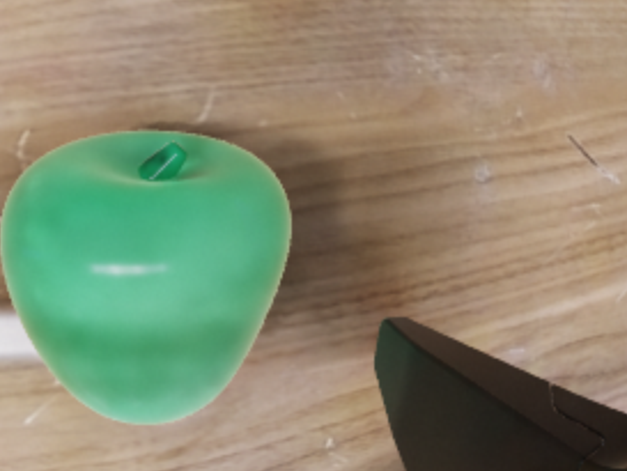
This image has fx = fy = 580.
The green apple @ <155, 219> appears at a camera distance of eleven centimetres.
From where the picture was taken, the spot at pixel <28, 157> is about sixteen centimetres away.
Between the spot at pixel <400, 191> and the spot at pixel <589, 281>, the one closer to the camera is the spot at pixel <400, 191>.
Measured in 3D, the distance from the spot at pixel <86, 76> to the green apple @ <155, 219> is eight centimetres.
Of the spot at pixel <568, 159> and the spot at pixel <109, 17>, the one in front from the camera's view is the spot at pixel <109, 17>.
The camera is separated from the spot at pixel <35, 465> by sixteen centimetres.
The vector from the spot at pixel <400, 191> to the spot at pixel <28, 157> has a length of twelve centimetres.
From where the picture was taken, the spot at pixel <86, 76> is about seventeen centimetres away.
